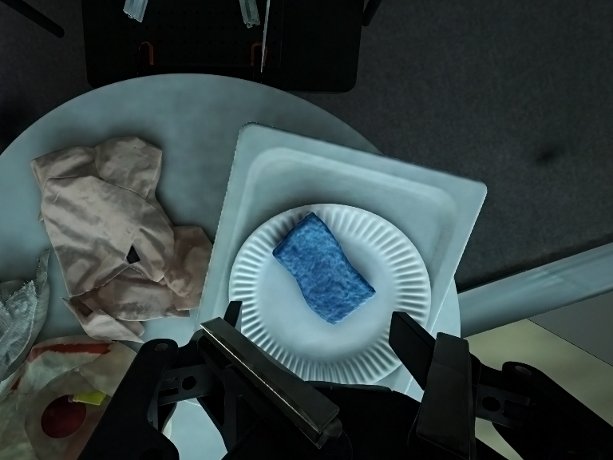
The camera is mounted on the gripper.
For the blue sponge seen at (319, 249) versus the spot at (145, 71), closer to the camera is the blue sponge seen at (319, 249).
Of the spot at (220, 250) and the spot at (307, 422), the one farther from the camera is the spot at (220, 250).
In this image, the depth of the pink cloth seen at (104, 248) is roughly 391mm.
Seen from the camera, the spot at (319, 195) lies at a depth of 283mm.
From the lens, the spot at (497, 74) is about 1184mm away.
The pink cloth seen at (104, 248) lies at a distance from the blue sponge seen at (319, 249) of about 384mm.
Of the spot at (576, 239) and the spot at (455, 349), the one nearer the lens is the spot at (455, 349).
